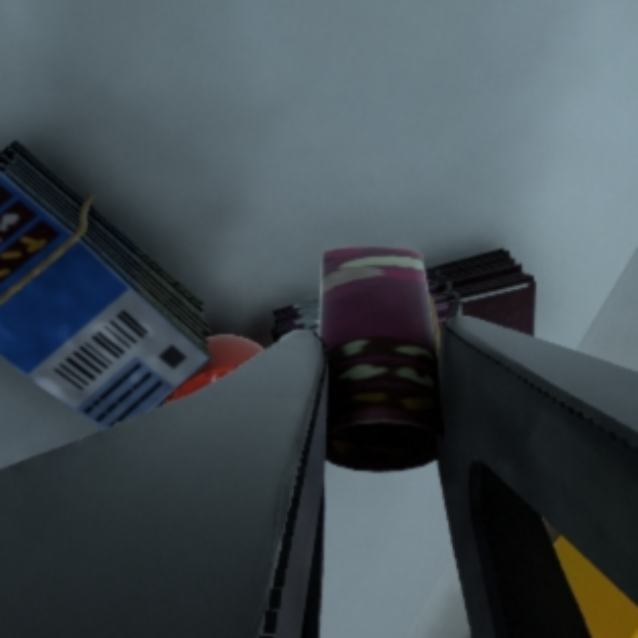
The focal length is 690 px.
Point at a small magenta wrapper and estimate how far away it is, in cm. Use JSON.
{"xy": [367, 410], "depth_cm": 7.2}
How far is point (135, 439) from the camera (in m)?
0.03
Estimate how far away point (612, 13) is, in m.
0.13
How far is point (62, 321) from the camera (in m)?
0.12
